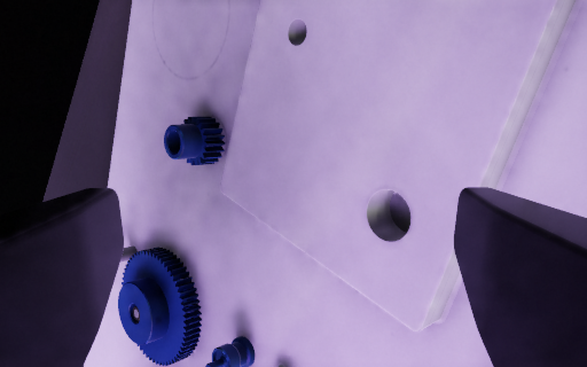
Given point (320, 76) and point (565, 215), the farther one from the lens is point (320, 76).
Between point (334, 153) and point (259, 141), the distance is 3.8 cm.
From the look of it, point (334, 153) is 19.0 cm from the camera.
In the comparison between point (61, 259) and point (259, 141), the closer to the camera is point (61, 259).
A straight line from point (61, 259) to point (555, 210) would be 6.0 cm long.
Between point (95, 190) and point (320, 76), the distance is 12.4 cm.
From the lens, point (95, 190) is about 7.9 cm away.
